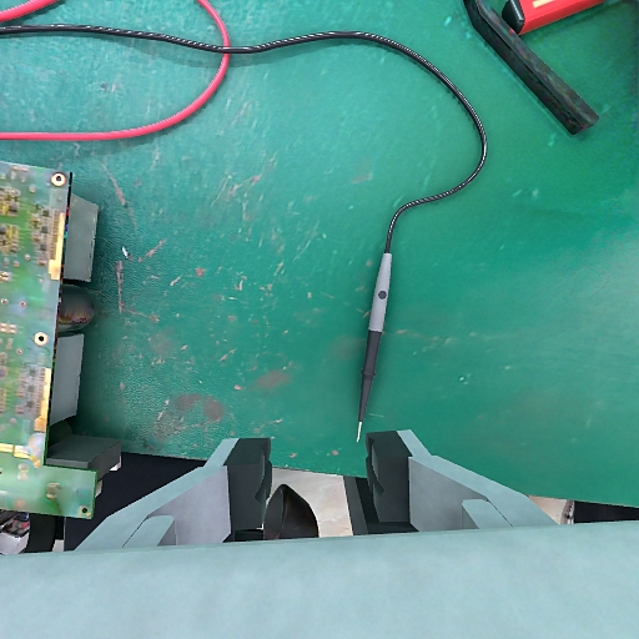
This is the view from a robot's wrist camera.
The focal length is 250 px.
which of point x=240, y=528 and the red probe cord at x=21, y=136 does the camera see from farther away The red probe cord at x=21, y=136.
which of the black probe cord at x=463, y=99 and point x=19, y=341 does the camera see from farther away The black probe cord at x=463, y=99.
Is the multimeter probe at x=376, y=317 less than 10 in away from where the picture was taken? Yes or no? Yes.
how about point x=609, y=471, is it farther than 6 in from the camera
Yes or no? Yes.
